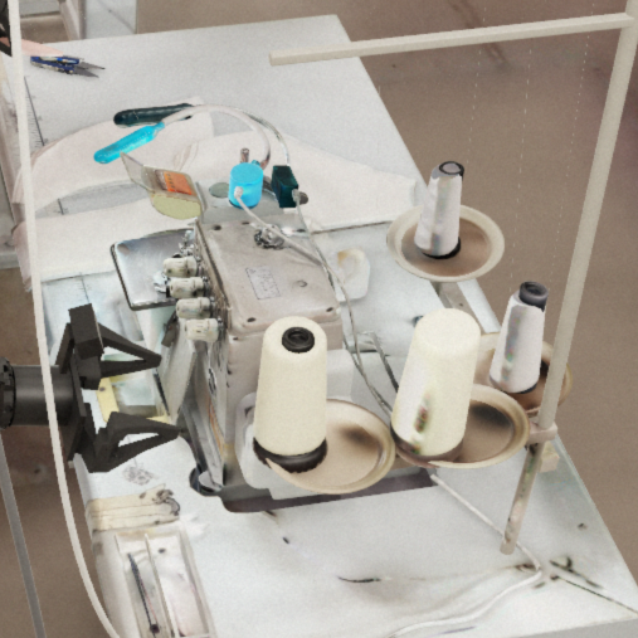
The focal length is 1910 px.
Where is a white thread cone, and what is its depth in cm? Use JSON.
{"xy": [526, 319], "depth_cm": 189.0}
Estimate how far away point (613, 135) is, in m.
1.64
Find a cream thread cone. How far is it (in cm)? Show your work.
Position in the image: (439, 351)
Opposite edges: (400, 382), (470, 393)
Span in pixels = sqrt((470 - 400)^2 + (393 - 382)^2) = 71 px
Actual span ≈ 6.5 cm
Depth = focal length * actual span / span in pixels = 1910 * 6.5 / 71 = 174.9 cm
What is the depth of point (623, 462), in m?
3.14
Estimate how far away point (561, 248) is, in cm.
356.4
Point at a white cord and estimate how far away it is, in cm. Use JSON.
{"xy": [400, 632], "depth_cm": 190.5}
